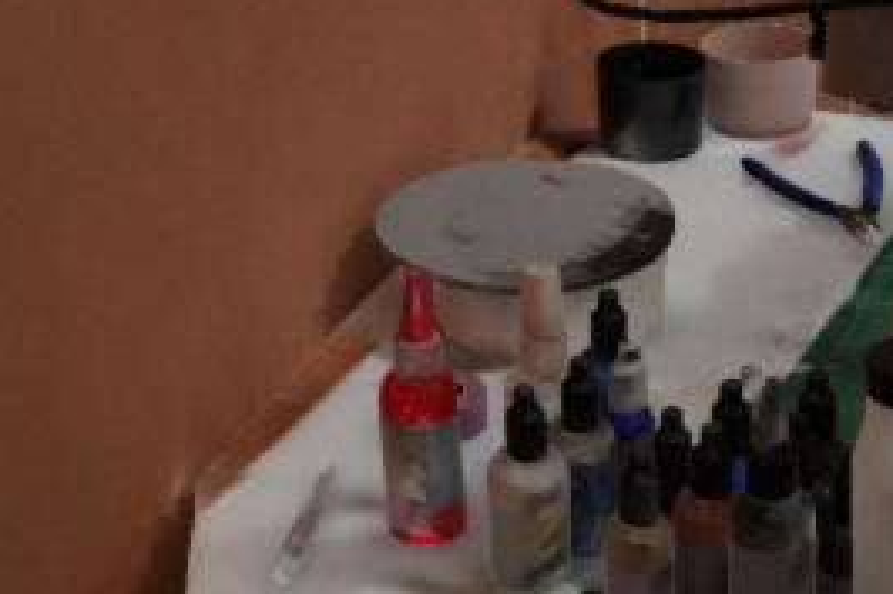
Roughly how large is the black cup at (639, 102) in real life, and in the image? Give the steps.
True span ≈ 6.3 cm
Edges: (598, 102), (705, 102)
Apparent span = 705 - 598 = 107 px
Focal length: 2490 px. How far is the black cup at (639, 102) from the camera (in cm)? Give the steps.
Depth = focal length * true span / apparent span = 2490 * 6.3 / 107 = 146.6 cm
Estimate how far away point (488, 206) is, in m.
1.303
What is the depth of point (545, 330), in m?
1.082
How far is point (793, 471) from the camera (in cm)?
96.7
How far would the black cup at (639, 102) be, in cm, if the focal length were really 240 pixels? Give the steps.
Depth = focal length * true span / apparent span = 240 * 6.3 / 107 = 14.1 cm
